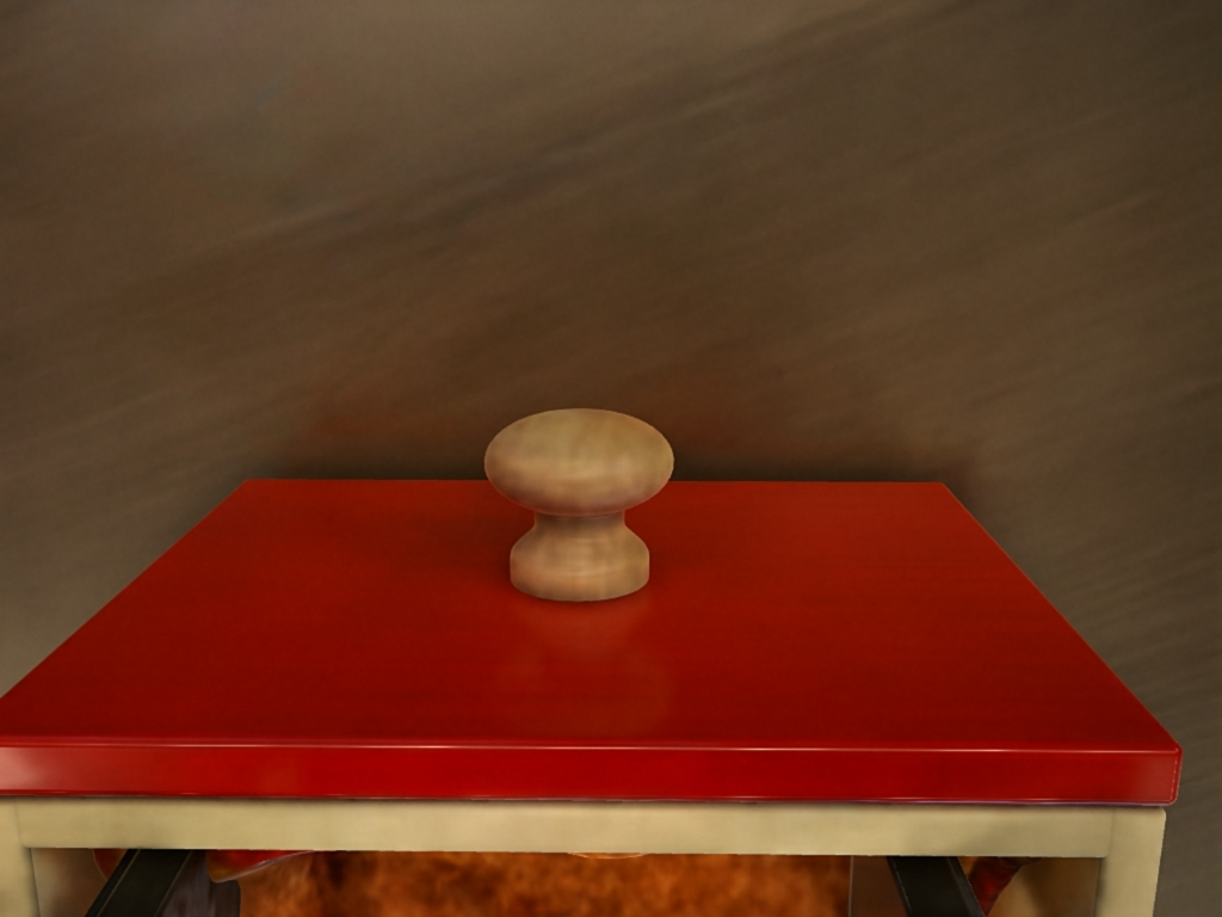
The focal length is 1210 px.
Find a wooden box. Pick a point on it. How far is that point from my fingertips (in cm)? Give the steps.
Where the fingertips would meet: pixel (554, 809), depth ≈ 14.4 cm
Wooden box: pixel (513, 610), depth ≈ 14.2 cm
Forward = object depth - fingertip depth = 14.2 - 14.4 = -0.2 cm
Right of the fingertips ≈ -0.5 cm
Down from the fingertips ≈ -2.4 cm
Total distance = √(forward² + right² + down²) = √((-0.2)² + (-0.5)² + (-2.4)²) = 2.5 cm
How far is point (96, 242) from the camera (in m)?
0.197
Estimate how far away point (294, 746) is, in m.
0.112
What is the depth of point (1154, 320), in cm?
19.8
